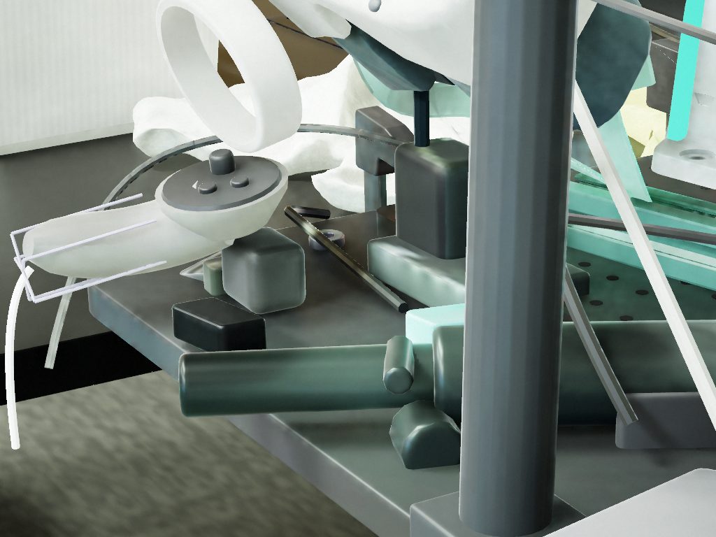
Relative to the camera, the spot at (x=447, y=117) sits at a depth of 135 centimeters.
The hex key near (x=340, y=255) is at a depth of 90 centimeters.
Measured from the camera, the farther of the spot at (x=108, y=535) and the spot at (x=545, y=528) is the spot at (x=108, y=535).
In camera coordinates, the spot at (x=319, y=520) has a depth of 230 centimeters.
From the lens, the spot at (x=569, y=340) is about 69 centimeters away.
Checking the spot at (x=126, y=301) against the spot at (x=428, y=417), the farther from the camera turns out to be the spot at (x=126, y=301).
Measured in 3D, the distance from the spot at (x=126, y=301) to the hex key near (x=340, y=255) is 11 centimeters.
